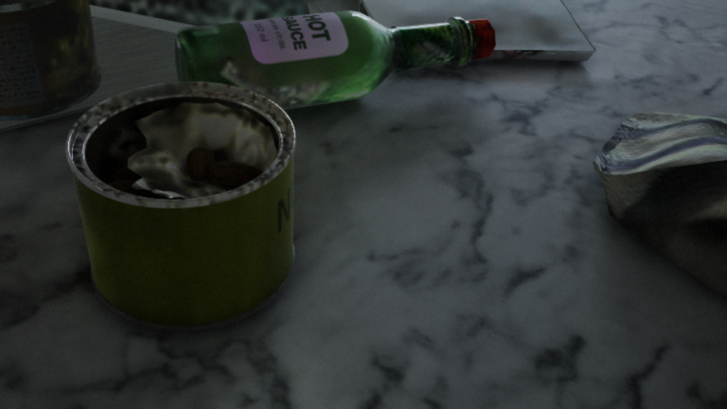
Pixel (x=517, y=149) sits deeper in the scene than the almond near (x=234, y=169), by 10.6 cm.
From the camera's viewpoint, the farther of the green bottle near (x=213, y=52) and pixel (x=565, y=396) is the green bottle near (x=213, y=52).
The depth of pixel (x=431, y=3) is 52.1 cm.
